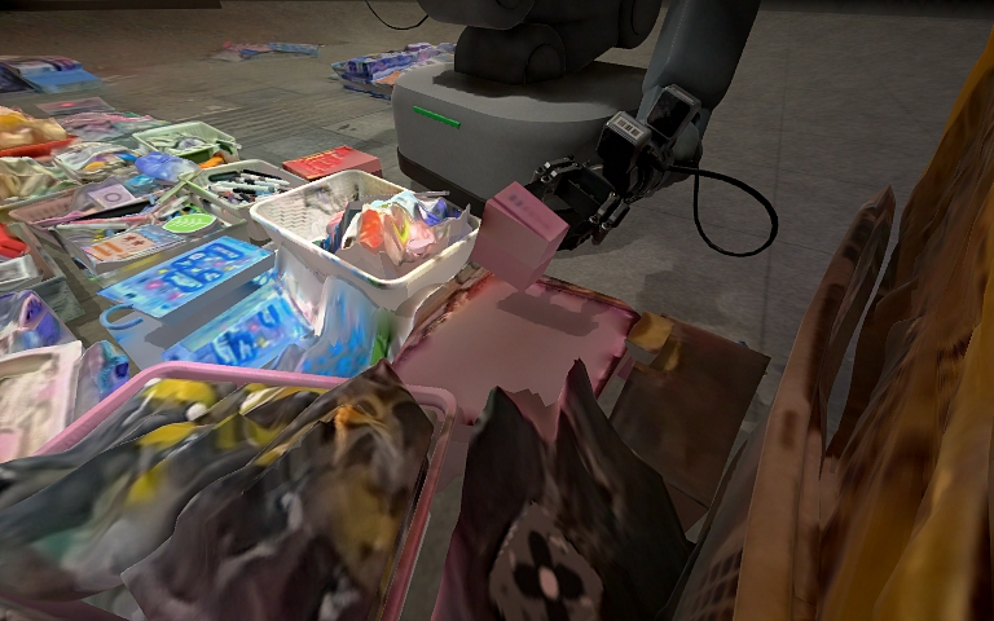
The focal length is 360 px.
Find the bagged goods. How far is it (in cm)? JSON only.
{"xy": [291, 506], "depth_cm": 20.1}
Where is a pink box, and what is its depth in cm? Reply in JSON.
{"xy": [502, 247], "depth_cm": 33.3}
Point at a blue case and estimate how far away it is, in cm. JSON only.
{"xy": [214, 268], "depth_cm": 40.6}
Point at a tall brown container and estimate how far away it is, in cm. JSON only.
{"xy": [764, 550], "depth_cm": 13.1}
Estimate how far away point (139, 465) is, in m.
0.227
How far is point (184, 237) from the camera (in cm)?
66.1
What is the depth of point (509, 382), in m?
0.324
